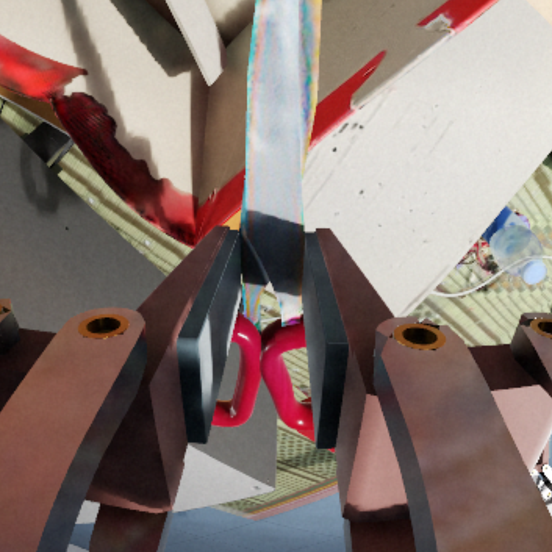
The camera is separated from the red handled scissors located at <285, 97> by 8.2 cm.
Measured in 3D, the distance from pixel <200, 196> to pixel <260, 252> is 10.4 cm.
The picture puts pixel <200, 196> at a depth of 19.9 cm.
The scene depth at pixel <255, 218> is 10.0 cm.
Along the camera's viewing axis, pixel <99, 241> is 42.7 cm out.
For pixel <247, 55> versus pixel <232, 402>, closer to the camera is pixel <232, 402>.
The camera's distance to pixel <11, 282> comes out to 30.7 cm.
